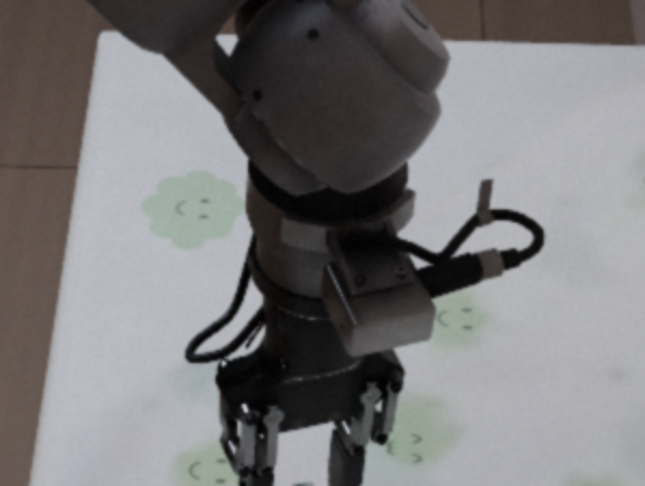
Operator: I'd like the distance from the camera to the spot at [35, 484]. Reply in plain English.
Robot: 1.61 m or so.
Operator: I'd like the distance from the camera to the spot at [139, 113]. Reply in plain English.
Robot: 1.93 m or so.
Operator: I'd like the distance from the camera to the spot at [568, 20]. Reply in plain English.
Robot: 3.05 m or so.
